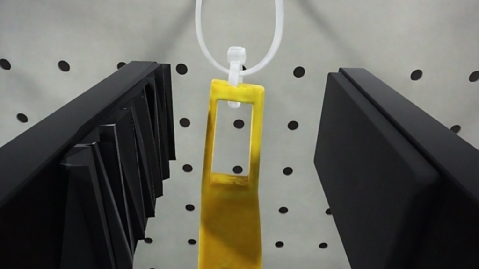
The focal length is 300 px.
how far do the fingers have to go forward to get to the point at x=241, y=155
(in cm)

Around 7.1 centimeters.

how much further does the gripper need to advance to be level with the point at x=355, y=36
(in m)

Around 0.073 meters.

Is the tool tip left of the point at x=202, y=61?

No.

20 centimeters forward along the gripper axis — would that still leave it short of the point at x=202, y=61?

No.

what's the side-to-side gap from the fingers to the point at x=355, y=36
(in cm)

5.1 centimeters right.

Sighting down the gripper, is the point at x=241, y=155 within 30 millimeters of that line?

No.

